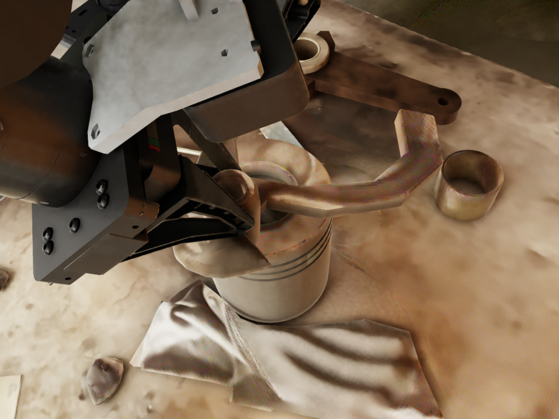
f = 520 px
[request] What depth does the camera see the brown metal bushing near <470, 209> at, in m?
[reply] 0.516 metres.
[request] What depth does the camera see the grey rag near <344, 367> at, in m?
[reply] 0.444 metres.
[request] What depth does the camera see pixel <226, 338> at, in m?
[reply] 0.460 metres.
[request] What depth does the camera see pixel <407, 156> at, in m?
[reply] 0.328 metres.
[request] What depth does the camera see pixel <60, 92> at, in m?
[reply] 0.184 metres.
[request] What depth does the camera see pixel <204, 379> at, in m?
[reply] 0.457 metres.
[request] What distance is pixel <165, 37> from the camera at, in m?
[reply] 0.178 metres.
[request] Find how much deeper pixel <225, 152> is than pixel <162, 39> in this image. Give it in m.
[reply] 0.095 metres.
